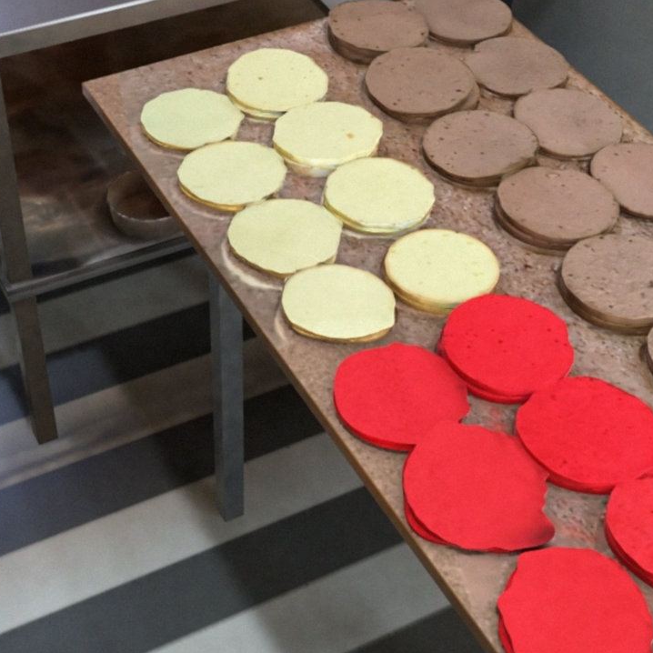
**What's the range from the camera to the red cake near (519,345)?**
around 1.50 meters

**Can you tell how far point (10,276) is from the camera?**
around 2.15 meters

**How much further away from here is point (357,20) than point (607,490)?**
around 0.64 meters

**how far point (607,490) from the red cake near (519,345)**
around 0.22 meters

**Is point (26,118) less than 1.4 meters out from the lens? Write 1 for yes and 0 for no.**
0

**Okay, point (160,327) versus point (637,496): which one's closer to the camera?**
point (637,496)

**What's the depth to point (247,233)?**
around 1.65 meters

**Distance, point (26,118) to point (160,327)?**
around 0.51 meters

